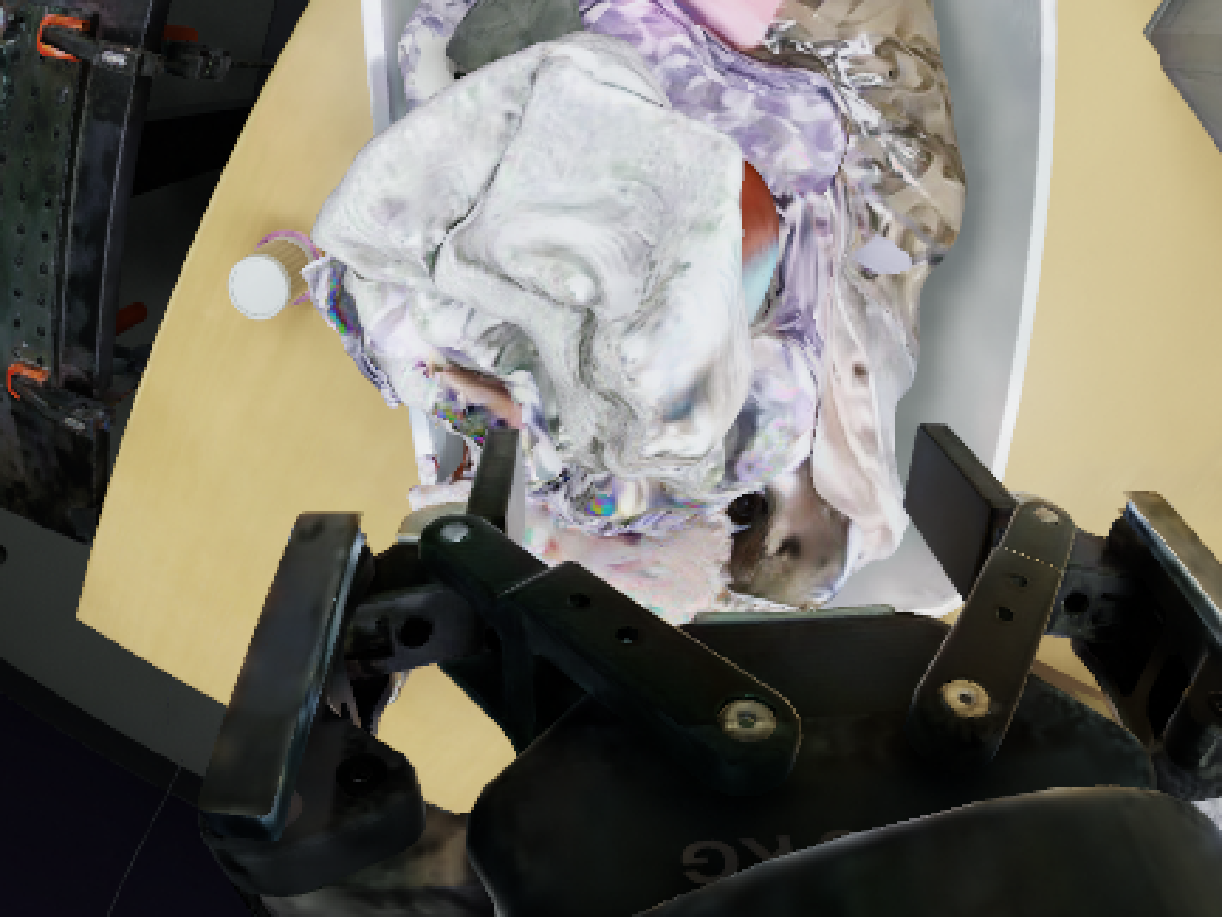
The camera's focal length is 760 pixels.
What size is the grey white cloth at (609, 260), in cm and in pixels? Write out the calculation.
Real size: about 14.8 cm
Edges: (398, 118), (753, 358)
Size in the image = sqrt((753 - 398)^2 + (358 - 118)^2) = 429 px
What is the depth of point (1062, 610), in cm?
11.2
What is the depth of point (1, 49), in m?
0.384
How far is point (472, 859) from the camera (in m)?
0.071
